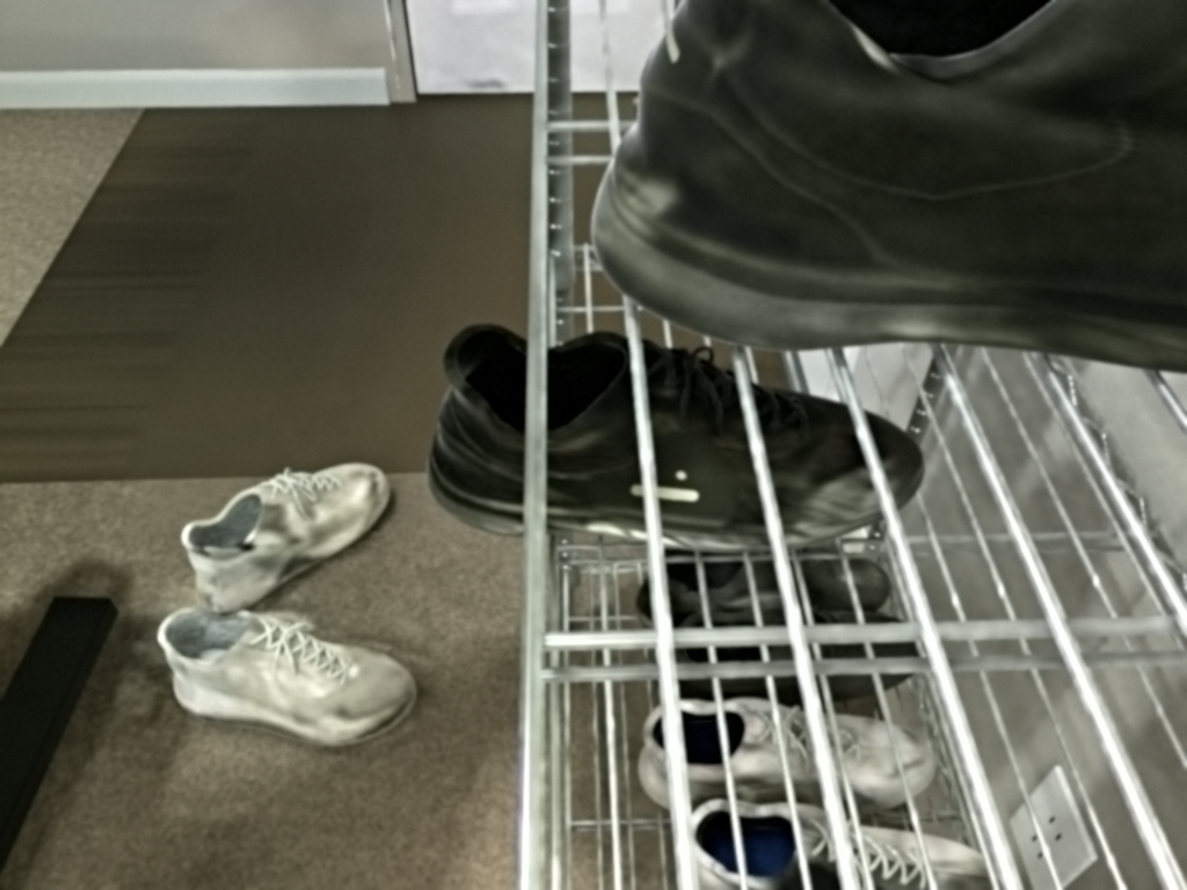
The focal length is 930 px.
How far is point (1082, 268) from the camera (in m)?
0.25
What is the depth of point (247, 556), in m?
1.17
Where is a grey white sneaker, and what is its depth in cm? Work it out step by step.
Pixel: (226, 551)
Opposite edges: (195, 580), (377, 469)
Size in pixels = √((377 - 195)² + (580 - 469)²) = 213 px
Actual size ≈ 27.9 cm
Depth = focal length · actual size / size in pixels = 930 · 27.9 / 213 = 121.8 cm
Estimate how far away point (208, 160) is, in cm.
202.6
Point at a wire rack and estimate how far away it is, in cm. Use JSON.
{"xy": [548, 272], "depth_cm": 77.5}
